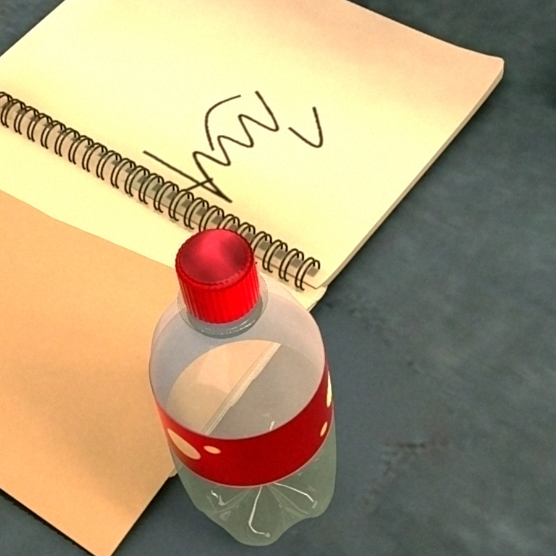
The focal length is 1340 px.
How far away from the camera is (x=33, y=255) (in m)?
0.557

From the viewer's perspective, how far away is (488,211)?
56.3 cm

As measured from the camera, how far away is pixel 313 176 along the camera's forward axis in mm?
573

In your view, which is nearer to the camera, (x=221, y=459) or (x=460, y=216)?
(x=221, y=459)

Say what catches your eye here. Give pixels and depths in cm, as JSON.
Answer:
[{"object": "clear plastic bottle", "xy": [233, 398], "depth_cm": 39.7}]

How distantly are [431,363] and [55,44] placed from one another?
24.7 cm

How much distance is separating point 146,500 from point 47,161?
0.174m

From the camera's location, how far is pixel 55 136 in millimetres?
598

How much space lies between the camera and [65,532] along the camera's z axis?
49.0 centimetres

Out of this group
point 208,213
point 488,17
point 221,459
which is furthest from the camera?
point 488,17

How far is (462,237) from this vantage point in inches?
21.89

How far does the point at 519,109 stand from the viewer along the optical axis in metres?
0.594

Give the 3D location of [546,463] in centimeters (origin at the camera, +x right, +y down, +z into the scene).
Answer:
(9.9, 6.8, 49.2)

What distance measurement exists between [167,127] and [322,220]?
3.51 inches

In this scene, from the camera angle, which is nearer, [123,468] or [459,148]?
[123,468]

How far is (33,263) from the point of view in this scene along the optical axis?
1.820ft

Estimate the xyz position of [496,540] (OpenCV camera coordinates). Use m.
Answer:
(0.078, 0.094, 0.476)

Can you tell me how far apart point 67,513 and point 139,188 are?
0.146 m
